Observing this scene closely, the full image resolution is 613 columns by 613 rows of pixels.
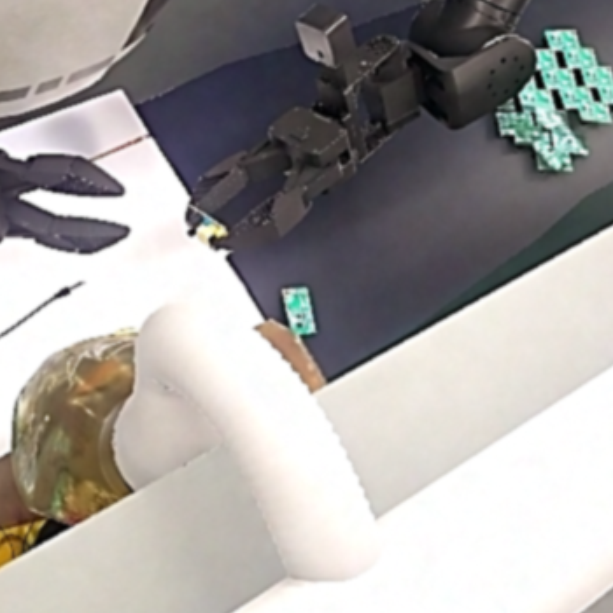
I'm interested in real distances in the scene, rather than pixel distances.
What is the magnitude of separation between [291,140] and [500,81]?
21.7 centimetres

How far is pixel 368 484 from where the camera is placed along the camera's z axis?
0.652m

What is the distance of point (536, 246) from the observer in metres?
1.395

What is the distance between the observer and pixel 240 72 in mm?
1266

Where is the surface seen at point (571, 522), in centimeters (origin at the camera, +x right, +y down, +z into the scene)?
(15.0, 12.4, 57.7)

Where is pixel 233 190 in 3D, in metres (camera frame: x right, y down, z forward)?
(-0.076, -0.120, 0.978)

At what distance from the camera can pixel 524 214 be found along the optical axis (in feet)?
4.593

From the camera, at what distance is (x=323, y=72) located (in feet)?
3.162

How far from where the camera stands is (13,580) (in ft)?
1.757

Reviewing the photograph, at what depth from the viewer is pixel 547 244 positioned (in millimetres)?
1404

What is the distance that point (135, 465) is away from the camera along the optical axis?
63.9cm

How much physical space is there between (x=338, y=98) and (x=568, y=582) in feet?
1.790

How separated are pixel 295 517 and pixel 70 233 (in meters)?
0.482

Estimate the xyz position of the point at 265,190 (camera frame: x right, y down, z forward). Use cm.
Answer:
(-5.5, -15.0, 123.1)

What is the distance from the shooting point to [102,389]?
0.737 meters
